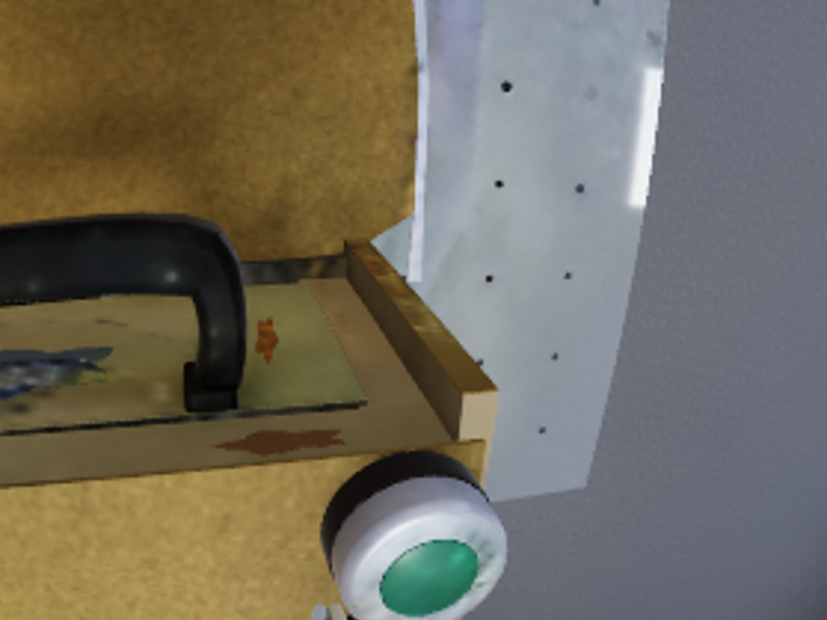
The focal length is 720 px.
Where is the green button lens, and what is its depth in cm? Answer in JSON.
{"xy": [437, 562], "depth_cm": 25.8}
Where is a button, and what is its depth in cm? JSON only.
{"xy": [372, 538], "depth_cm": 25.2}
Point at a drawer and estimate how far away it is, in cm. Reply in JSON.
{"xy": [173, 336], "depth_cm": 38.0}
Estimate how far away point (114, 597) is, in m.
0.287
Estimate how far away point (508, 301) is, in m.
0.732
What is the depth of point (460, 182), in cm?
65.7
